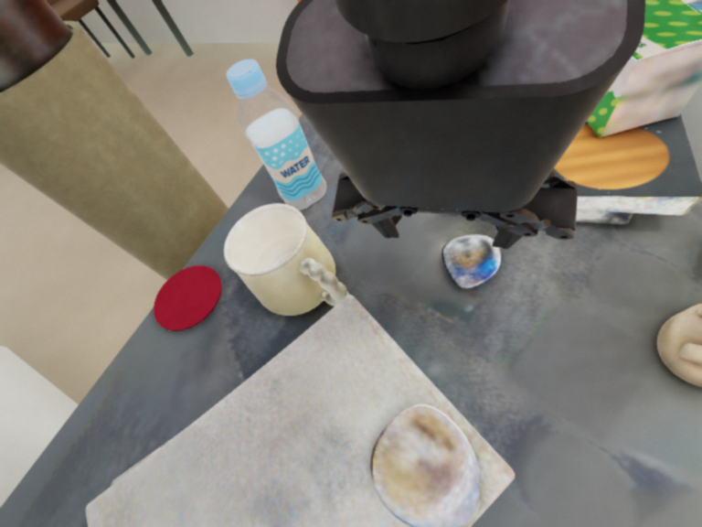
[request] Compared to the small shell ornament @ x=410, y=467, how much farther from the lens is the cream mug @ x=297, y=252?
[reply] 0.098 m
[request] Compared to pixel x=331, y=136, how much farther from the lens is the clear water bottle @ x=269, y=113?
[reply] 0.204 m
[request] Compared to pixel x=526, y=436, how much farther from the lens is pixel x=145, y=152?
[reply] 0.141 m
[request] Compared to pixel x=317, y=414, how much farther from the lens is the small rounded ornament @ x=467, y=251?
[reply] 0.122 m
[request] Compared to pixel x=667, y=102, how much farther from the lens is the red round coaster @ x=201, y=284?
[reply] 0.105 m
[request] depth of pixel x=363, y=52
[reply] 0.101 m
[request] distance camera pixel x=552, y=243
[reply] 0.328 m
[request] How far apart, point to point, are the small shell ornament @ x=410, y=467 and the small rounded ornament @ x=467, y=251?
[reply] 0.216 m
